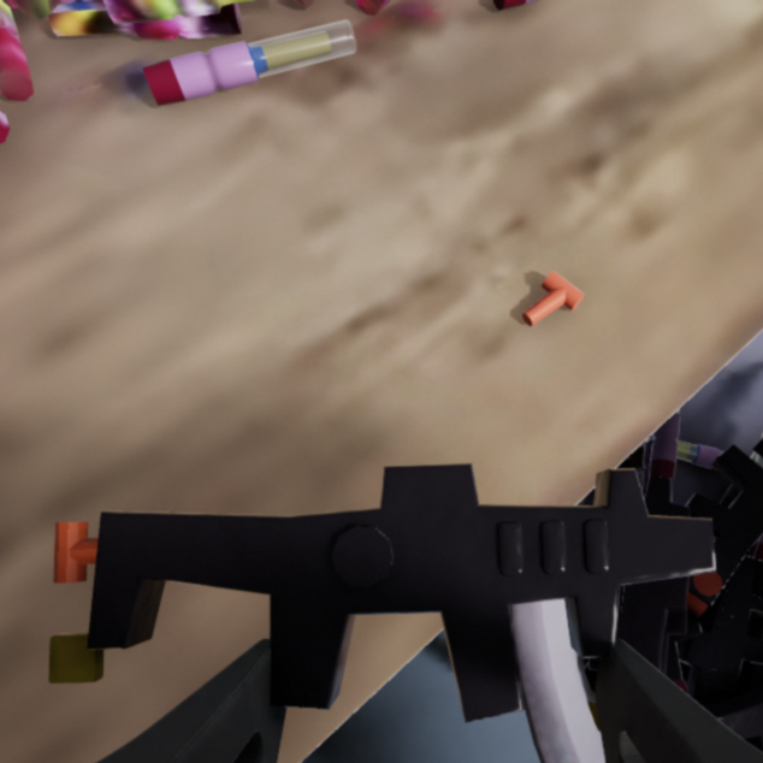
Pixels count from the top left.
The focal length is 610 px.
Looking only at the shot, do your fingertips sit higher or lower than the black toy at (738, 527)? lower
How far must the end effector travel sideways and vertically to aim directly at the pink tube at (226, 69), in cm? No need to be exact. left: 7, up: 10
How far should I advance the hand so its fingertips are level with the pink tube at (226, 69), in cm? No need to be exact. 14
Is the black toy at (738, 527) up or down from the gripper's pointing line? down
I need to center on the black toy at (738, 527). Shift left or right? right
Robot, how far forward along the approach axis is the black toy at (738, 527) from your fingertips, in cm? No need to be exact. 15
